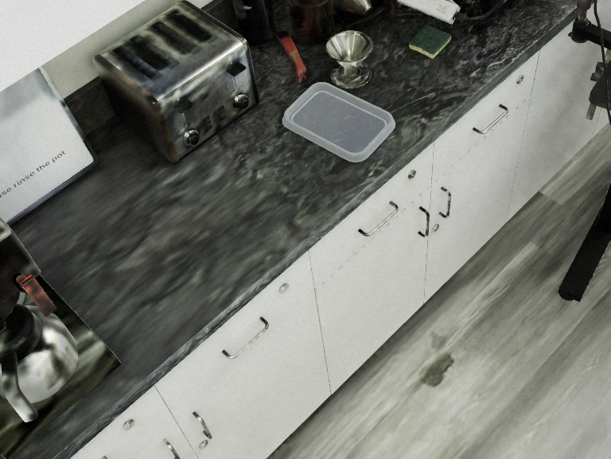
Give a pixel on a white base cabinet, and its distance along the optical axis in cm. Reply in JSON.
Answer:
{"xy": [459, 207], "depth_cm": 202.2}

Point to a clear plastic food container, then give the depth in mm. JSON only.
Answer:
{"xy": [327, 126], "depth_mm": 1665}

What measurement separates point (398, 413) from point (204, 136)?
1024 millimetres

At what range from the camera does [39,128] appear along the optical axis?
1.548m

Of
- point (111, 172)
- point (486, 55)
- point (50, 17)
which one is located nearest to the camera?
point (50, 17)

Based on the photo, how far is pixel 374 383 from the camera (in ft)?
7.318

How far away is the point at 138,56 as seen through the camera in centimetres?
157.6

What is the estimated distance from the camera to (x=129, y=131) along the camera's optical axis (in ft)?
5.630

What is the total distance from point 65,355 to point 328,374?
0.878 meters

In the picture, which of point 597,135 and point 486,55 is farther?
point 597,135

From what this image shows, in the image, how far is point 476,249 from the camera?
2.329 meters

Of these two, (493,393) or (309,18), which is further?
(493,393)

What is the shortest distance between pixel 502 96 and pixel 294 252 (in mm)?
702

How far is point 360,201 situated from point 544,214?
1186mm

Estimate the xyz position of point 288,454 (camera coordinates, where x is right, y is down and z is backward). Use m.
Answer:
(-0.048, 0.637, -2.128)

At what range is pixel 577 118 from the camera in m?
2.338

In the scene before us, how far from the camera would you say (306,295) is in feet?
5.389

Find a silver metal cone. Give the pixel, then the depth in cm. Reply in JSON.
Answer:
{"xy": [346, 42], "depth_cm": 172.7}

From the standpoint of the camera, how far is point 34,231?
1567 mm

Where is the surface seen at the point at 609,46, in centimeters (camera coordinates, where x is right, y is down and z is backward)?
(50.6, -30.4, -125.0)

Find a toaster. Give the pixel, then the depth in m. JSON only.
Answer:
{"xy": [196, 100], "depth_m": 1.567}
